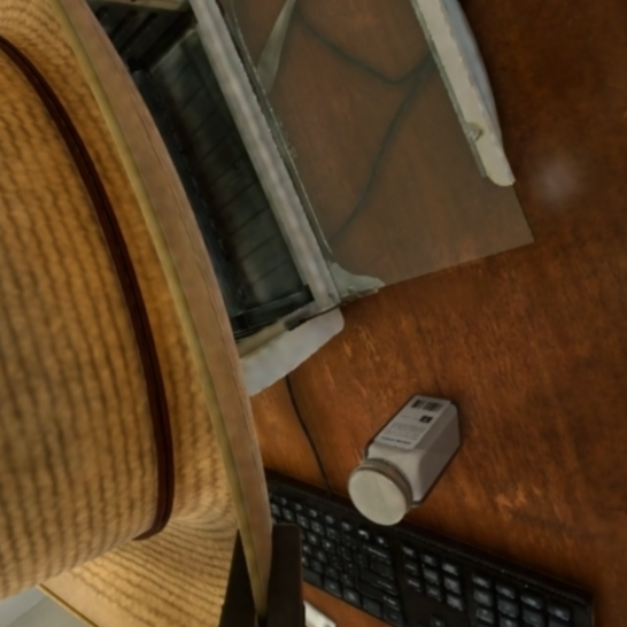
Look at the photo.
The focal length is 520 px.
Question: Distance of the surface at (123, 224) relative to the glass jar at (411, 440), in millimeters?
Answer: ~289 mm

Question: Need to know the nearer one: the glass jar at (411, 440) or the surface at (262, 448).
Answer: That would be the glass jar at (411, 440).

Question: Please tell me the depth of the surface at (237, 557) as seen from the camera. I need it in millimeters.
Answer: Maybe 116 mm.

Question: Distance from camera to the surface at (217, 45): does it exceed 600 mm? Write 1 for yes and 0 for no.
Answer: 0

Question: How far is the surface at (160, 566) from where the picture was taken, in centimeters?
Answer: I'd say 25.1 cm.

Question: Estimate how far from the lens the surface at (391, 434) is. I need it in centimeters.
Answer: The surface at (391, 434) sits about 38.8 cm away.

